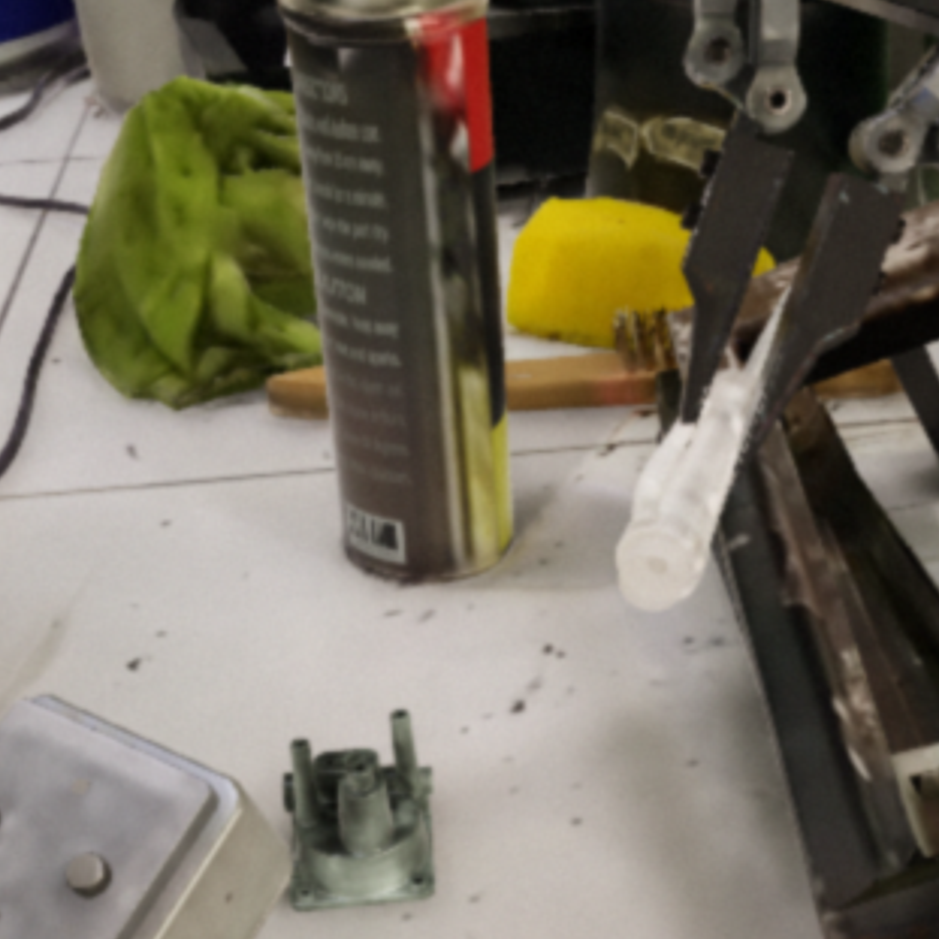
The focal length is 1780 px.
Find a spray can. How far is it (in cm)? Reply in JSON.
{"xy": [442, 493], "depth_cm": 61.3}
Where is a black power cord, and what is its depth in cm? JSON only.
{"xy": [4, 460], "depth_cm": 71.4}
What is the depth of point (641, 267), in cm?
77.5
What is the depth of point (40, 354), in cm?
80.1
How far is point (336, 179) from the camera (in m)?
0.57
